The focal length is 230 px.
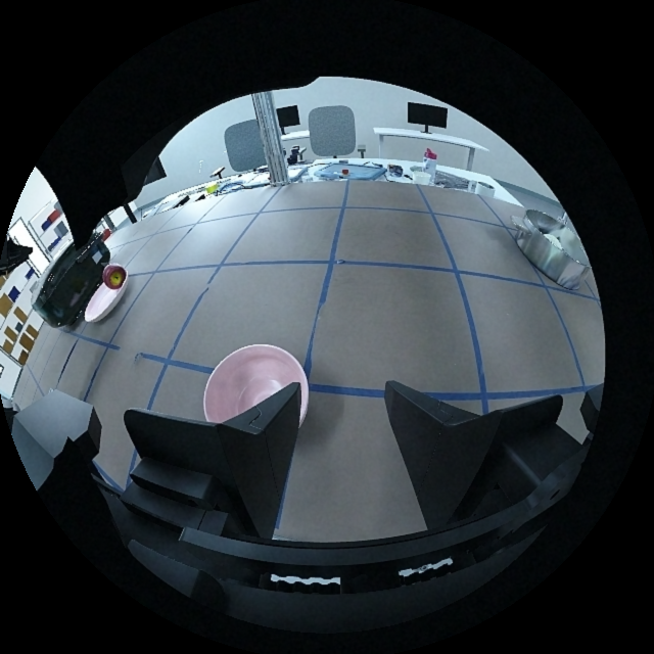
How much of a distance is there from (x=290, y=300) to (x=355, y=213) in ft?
1.045

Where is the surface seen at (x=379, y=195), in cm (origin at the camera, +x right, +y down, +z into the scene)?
(15.4, -38.5, 58.8)

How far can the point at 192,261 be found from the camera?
0.489 m

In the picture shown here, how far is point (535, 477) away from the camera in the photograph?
0.96 inches

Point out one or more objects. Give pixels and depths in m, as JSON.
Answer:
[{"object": "pink plate", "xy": [93, 313], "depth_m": 0.435}, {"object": "silver metal pot", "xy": [535, 248], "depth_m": 0.355}, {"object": "dark red apple", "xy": [115, 280], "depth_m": 0.448}]

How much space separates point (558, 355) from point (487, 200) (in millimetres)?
609

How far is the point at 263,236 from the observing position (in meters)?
0.503

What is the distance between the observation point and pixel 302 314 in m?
0.351

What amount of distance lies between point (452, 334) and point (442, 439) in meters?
0.289

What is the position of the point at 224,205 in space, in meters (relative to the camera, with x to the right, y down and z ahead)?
(-0.364, -0.429, 0.681)

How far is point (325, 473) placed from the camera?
0.716ft

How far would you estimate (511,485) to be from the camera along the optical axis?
0.030 meters

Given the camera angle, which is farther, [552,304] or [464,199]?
[464,199]

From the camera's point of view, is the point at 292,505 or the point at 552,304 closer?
the point at 292,505

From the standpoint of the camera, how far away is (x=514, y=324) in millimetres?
298

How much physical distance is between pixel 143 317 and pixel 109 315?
18.5 centimetres

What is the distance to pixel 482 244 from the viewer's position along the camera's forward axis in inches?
16.72

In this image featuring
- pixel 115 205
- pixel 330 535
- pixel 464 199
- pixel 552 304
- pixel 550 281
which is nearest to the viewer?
pixel 115 205
